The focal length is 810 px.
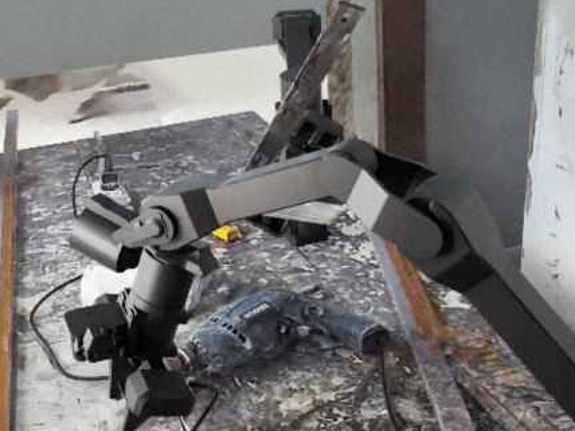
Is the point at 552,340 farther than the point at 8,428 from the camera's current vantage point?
No

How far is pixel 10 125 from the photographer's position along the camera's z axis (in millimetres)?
2257

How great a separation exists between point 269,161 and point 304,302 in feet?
0.769

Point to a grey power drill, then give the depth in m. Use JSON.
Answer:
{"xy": [242, 341], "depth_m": 1.018}

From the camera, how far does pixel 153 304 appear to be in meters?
0.791

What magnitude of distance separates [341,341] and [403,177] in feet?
1.388

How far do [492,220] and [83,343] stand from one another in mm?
396

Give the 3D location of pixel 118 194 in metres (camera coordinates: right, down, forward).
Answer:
(-0.333, -0.042, 1.598)

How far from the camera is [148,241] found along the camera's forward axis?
0.756 m

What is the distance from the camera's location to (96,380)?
1.025 meters

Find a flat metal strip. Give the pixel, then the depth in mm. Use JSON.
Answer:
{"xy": [302, 97], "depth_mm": 893}

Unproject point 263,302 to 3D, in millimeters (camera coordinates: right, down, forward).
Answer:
(-31, 116, 1067)

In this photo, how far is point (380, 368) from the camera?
1003 millimetres

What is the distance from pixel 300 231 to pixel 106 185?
44.9cm

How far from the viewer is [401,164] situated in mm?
688

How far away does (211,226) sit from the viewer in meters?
0.736

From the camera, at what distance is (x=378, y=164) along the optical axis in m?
0.688

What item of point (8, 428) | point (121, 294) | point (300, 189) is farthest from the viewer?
point (8, 428)

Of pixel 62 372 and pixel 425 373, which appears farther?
pixel 62 372
